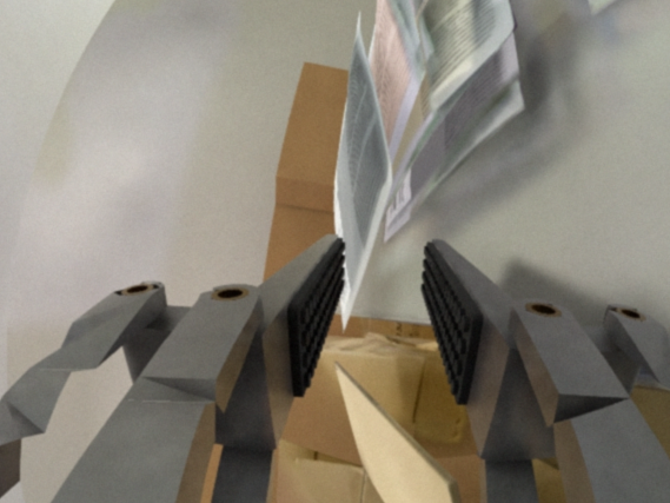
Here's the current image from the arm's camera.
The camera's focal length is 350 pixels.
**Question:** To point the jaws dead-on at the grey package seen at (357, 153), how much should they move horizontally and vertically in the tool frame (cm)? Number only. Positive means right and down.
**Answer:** -1.3, -4.5

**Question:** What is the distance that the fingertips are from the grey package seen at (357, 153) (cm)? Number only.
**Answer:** 6.9

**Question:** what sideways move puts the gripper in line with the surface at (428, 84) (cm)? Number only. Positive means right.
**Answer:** 1.7

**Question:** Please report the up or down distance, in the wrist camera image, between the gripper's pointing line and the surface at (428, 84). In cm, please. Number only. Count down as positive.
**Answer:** -7.2

